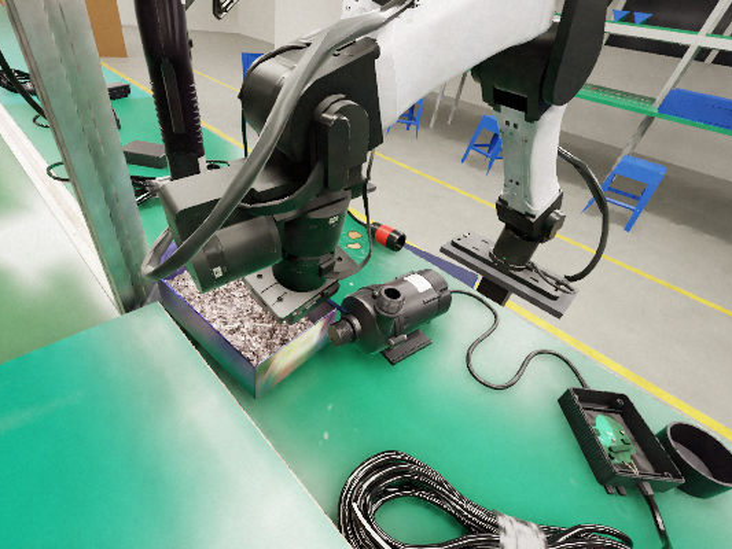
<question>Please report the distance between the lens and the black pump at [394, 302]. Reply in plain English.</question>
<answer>Depth: 13.2 inches.</answer>
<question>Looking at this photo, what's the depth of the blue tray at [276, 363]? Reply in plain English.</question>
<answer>Depth: 13.4 inches.</answer>
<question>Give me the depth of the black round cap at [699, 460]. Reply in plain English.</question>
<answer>Depth: 15.4 inches.</answer>
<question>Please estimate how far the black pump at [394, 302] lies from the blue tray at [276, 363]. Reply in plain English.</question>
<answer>About 5.2 inches, straight-line.</answer>
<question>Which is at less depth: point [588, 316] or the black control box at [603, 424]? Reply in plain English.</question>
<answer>the black control box at [603, 424]</answer>
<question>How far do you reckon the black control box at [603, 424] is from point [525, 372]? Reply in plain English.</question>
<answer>Estimated: 3.5 inches.</answer>
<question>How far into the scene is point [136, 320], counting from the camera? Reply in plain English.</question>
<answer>13.9 inches.</answer>
